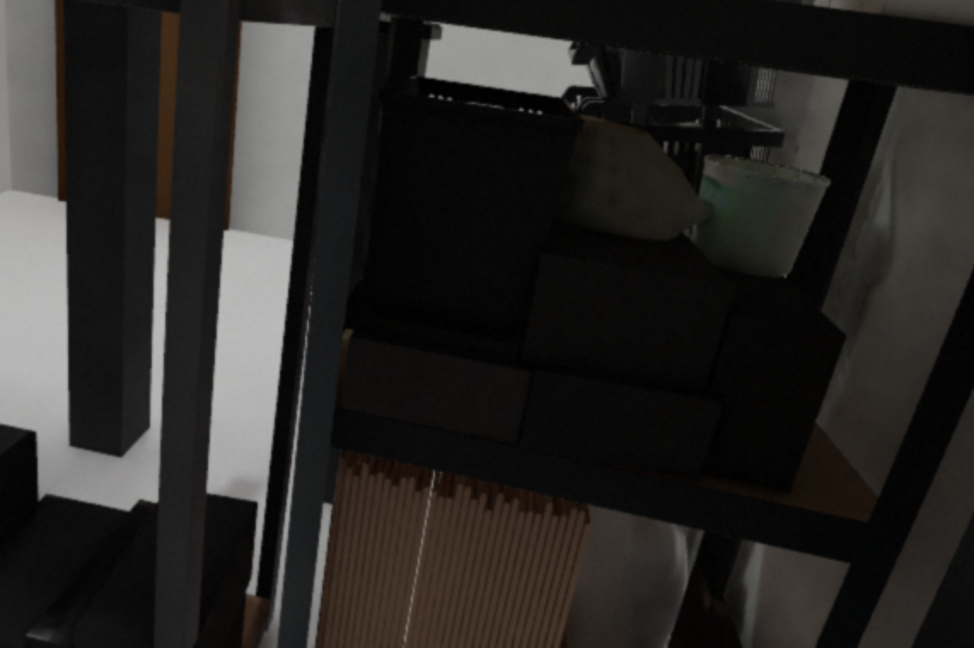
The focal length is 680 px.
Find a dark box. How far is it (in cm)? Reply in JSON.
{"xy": [628, 297], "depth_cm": 66.8}
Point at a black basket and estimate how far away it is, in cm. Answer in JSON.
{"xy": [432, 261], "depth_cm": 70.4}
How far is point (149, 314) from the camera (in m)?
1.709
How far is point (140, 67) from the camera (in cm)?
146.6
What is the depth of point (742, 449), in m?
0.694
